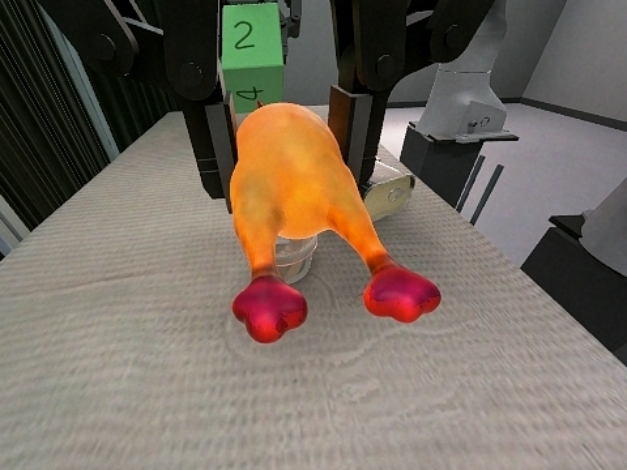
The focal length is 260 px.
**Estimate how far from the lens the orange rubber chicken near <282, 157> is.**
Estimated at 73 millimetres.

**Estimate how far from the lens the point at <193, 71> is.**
Estimated at 61 millimetres.

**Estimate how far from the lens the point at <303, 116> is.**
Estimated at 82 millimetres.

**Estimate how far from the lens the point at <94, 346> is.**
Estimated at 212 millimetres.

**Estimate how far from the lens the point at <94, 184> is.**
Estimated at 444 millimetres.

